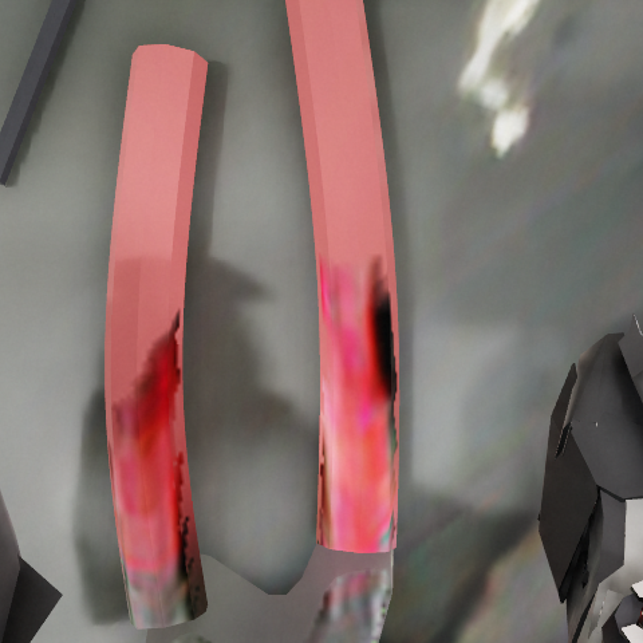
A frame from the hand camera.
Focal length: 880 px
How far in front of the end effector tip, along its axis, is the spot at (366, 340)? Tell me briefly.
Looks like 1.5 centimeters.

How far in front of the end effector tip, along its axis, is the spot at (330, 311)? Tell me briefly.
Looks like 2.1 centimeters.

How far in front of the end effector tip, along its axis, is the spot at (150, 63)? Tell me briefly.
Looks like 5.1 centimeters.

For the next grasp on the spot at (366, 340), shift left or shift right? Tell me briefly.
Confirmed: right.

Determine whether the gripper is lined up with the spot at (330, 311) to a tolerance of 2.7 centimeters.
yes

How much lateral travel brings the tool tip in line with the spot at (150, 63)? Tell me briefly.
2.2 centimeters left, more or less.

